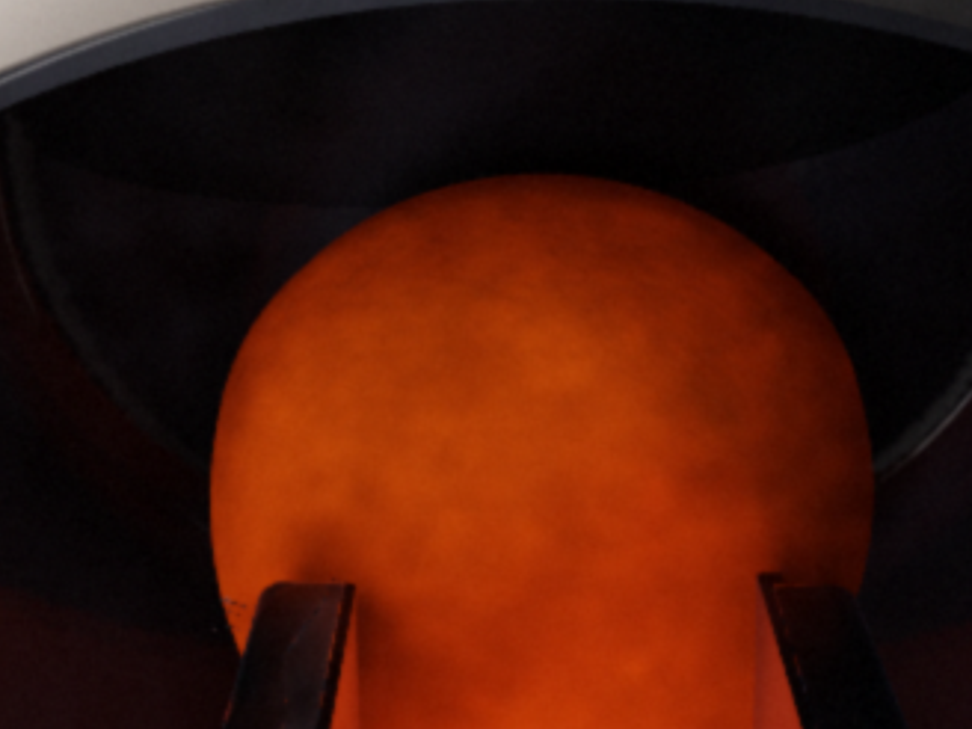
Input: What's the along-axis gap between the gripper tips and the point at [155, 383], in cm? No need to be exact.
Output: I'd say 4 centimeters.
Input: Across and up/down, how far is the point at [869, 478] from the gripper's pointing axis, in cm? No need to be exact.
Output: To line the gripper up with the point at [869, 478] in its own frame, it should move 3 centimeters right and 1 centimeter up.
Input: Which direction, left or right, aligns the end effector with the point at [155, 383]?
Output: Left for the point at [155, 383].
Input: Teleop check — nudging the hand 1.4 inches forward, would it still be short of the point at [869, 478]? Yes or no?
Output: no
